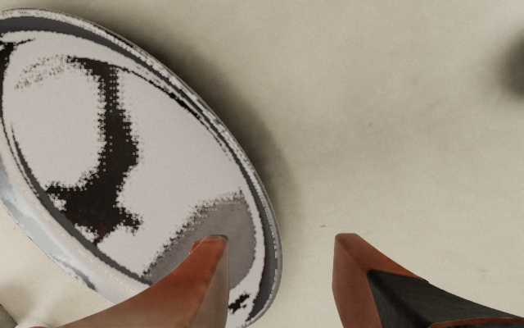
**How much up-down offset separates the surface at [3, 29] from the TCP's approach line in the tool frame?
Options: up by 82 millimeters | down by 82 millimeters**
up by 82 millimeters

**How far would the fingers have to move in a straight line to touch the surface at [394, 136]?
Options: 39 millimeters | 311 millimeters | 77 millimeters | 155 millimeters**
77 millimeters

**Would moving the gripper 45 millimeters in its pointing direction leave it still before the surface at [115, 97]?
Options: Yes | No**
Yes

**Is the target, the surface at [3, 29], left or right of where the fingers are?
Options: right | left**
left

**For a straight-on approach to the surface at [115, 97], what lateral and vertical repositioning does the gripper need first?
Options: right by 92 millimeters, down by 44 millimeters | left by 92 millimeters, down by 44 millimeters | left by 92 millimeters, up by 44 millimeters | right by 92 millimeters, up by 44 millimeters**
left by 92 millimeters, up by 44 millimeters

**If the hand keeps moving straight where it points, how far until the fingertips are level with the surface at [3, 29]?
Options: 178 millimeters | 520 millimeters | 104 millimeters | 304 millimeters**
104 millimeters

